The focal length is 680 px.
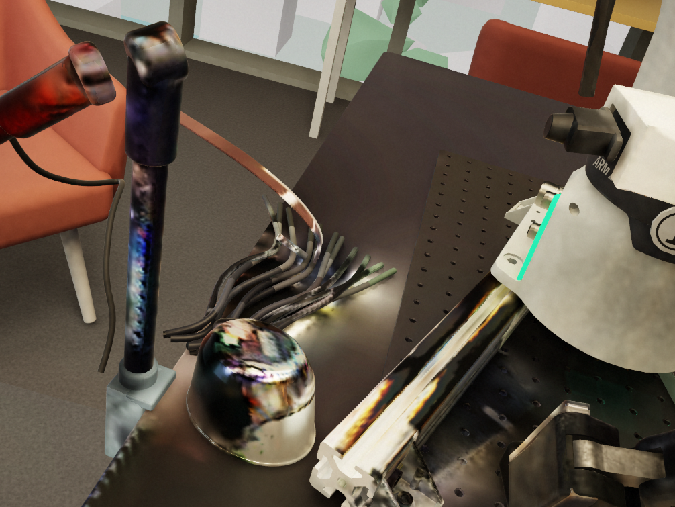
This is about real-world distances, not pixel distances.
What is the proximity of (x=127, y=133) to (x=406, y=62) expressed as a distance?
0.848 meters

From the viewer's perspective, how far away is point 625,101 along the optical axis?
0.215 m

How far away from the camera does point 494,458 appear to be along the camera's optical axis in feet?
1.484

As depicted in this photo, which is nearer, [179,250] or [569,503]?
[569,503]

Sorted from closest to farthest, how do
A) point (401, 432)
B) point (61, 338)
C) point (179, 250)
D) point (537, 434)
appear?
point (537, 434) → point (401, 432) → point (61, 338) → point (179, 250)

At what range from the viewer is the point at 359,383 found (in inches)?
19.68

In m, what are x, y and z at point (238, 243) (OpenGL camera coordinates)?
(-0.296, 0.030, -2.048)

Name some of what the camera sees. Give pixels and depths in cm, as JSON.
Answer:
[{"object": "shiny cup", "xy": [239, 359], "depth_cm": 41.0}]

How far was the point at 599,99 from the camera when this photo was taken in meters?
1.780

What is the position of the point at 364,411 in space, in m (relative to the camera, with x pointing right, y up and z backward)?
(0.016, -0.095, -0.410)

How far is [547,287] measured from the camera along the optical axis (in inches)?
19.96

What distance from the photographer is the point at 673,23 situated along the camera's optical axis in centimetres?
40.9

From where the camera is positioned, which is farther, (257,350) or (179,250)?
(179,250)

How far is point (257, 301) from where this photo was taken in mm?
547

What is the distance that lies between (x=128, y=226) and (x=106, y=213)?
55.2 cm

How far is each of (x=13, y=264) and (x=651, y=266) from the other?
1.677 m

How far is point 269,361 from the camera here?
16.28 inches

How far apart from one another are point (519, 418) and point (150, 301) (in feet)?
0.883
